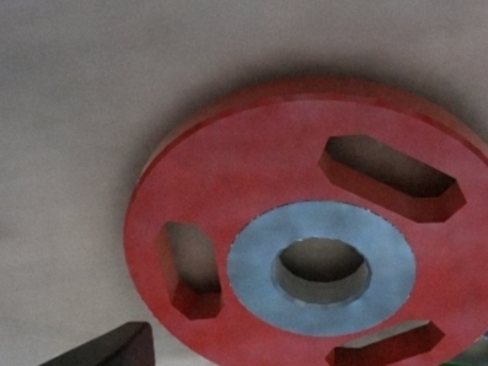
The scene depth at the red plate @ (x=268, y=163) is 12.2cm.
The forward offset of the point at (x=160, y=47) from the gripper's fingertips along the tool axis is 2.5cm.
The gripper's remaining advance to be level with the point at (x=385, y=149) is 3.8cm.
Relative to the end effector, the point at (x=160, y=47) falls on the left.
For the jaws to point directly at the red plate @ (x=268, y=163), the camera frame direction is up.
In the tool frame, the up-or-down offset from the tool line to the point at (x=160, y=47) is 5.3cm up.
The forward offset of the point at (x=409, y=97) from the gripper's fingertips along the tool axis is 2.5cm.
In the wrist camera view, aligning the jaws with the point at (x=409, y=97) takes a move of 0.8cm to the right and 4.4cm up.
